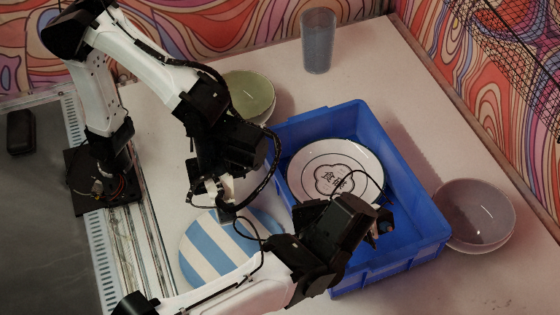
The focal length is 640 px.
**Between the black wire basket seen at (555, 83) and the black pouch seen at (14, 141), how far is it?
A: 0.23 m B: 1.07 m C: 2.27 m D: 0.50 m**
B

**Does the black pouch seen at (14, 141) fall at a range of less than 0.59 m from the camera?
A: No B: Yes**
A

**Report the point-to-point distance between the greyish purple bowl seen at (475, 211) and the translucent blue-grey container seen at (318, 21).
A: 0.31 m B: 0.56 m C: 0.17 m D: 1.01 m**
B

